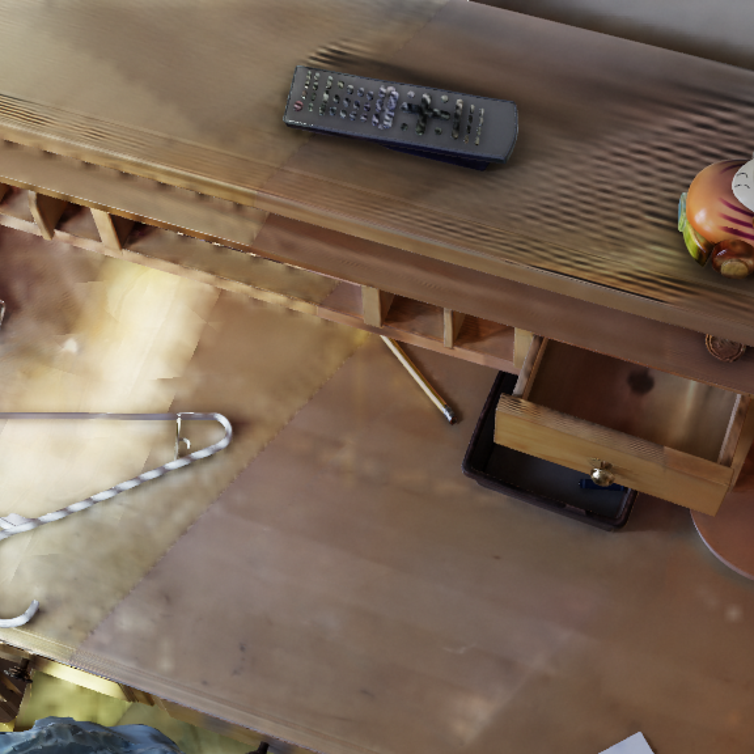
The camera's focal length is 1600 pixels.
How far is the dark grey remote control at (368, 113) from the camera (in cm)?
133.0
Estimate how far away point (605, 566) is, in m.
1.573
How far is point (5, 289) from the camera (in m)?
1.747
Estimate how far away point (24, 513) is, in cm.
163.3
